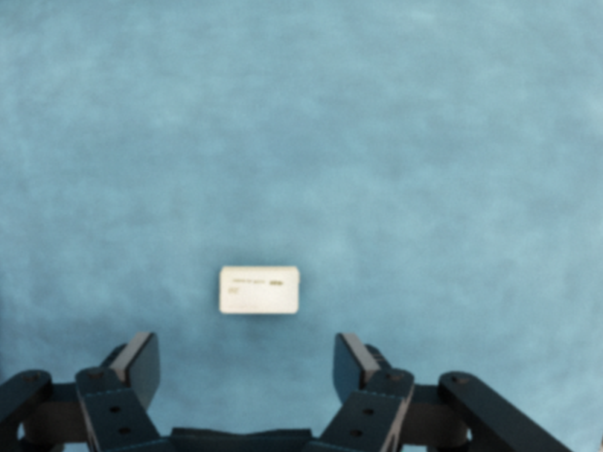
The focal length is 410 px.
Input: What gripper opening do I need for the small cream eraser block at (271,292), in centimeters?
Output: roughly 3 cm
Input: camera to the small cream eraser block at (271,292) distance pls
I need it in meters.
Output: roughly 0.23 m
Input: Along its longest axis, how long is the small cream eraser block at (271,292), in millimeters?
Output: roughly 43 mm
